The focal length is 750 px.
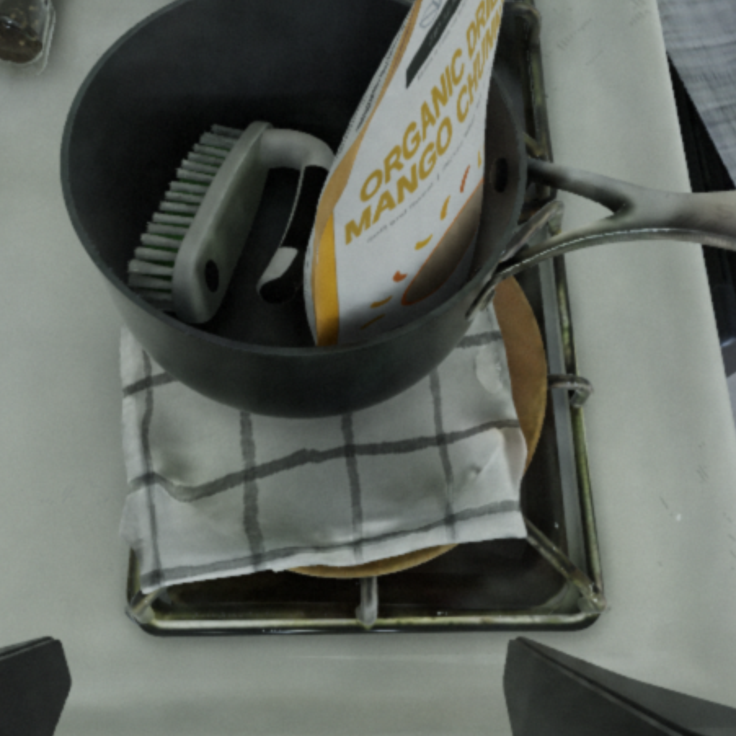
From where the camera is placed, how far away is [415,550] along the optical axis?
30.9 cm

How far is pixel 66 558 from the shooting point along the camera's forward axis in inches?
13.76

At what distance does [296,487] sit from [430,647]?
106mm

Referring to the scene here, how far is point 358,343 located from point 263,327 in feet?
0.330

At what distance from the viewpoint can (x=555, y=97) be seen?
17.55 inches

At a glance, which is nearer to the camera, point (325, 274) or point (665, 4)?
point (325, 274)

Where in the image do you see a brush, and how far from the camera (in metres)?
(217, 183), 0.309 metres

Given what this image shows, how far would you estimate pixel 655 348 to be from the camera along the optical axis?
38.9 cm

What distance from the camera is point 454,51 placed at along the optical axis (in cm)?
20.2

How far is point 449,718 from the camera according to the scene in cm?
32.9

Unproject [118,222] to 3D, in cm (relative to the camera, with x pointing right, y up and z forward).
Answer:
(-10.8, 6.3, 32.2)

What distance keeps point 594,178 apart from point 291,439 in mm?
154

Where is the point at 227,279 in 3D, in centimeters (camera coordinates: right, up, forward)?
(-6.1, 3.8, 32.4)

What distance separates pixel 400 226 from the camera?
220mm

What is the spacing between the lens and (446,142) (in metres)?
0.216

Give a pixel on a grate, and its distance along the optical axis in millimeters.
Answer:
(591, 586), 320 millimeters

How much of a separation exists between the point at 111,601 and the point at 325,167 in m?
0.220

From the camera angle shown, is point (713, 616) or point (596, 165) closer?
point (713, 616)

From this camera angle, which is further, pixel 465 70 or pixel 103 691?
pixel 103 691
